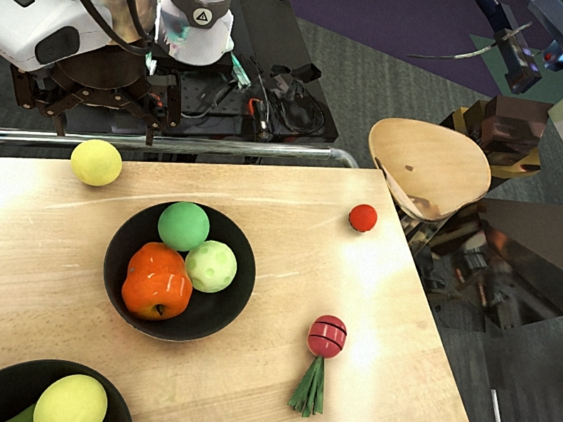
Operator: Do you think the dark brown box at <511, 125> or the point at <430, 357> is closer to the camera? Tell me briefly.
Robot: The point at <430, 357>, I think.
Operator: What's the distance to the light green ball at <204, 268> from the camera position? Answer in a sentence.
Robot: The light green ball at <204, 268> sits about 46.1 centimeters away.
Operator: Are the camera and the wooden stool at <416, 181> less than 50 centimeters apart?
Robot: no
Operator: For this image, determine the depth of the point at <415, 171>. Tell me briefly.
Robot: 87.6 centimeters or so.
